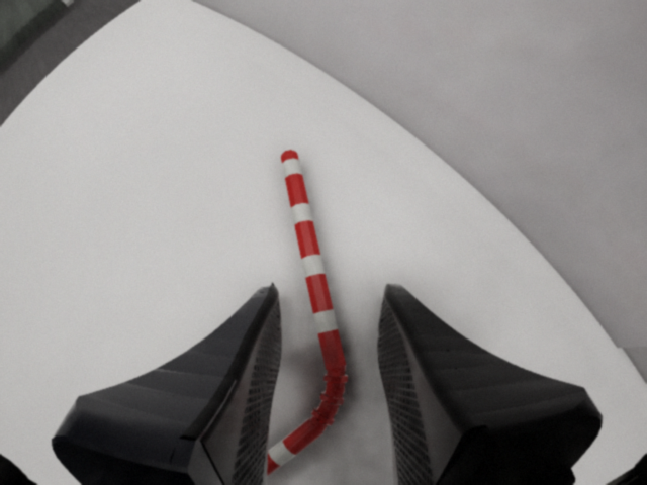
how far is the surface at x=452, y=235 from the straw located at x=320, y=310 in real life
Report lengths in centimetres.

About 6.1 cm.

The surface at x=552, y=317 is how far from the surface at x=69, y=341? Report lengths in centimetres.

About 21.6 cm.

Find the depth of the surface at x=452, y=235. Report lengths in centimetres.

About 12.1 cm.

